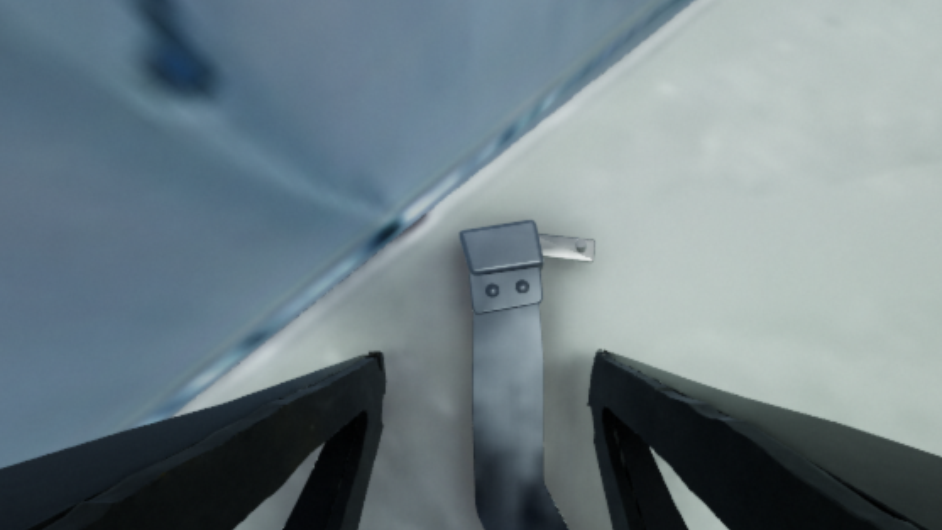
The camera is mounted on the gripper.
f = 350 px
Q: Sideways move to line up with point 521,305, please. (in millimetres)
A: right 9 mm
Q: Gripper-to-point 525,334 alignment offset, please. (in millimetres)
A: right 10 mm and up 4 mm
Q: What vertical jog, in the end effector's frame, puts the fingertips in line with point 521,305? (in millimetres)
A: up 11 mm
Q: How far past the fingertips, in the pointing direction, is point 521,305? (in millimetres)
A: 16 mm
